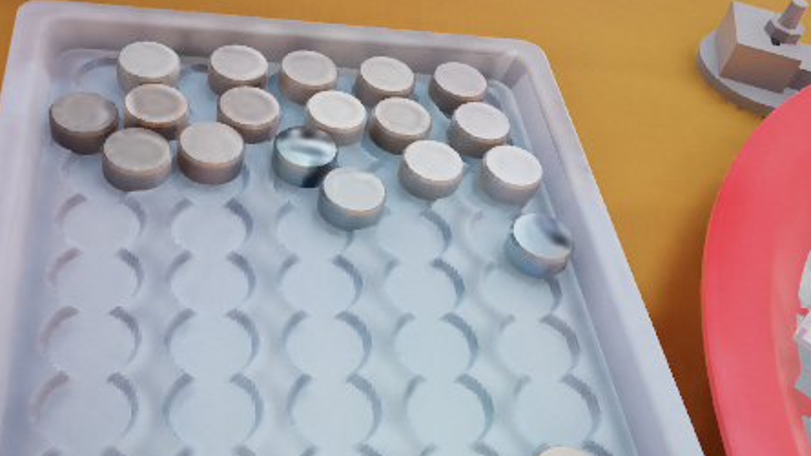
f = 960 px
> gripper aperture needed for the battery seen at x=534, y=248?
roughly 1.1 cm
> Depth reading at the battery seen at x=534, y=248?
roughly 15.6 cm
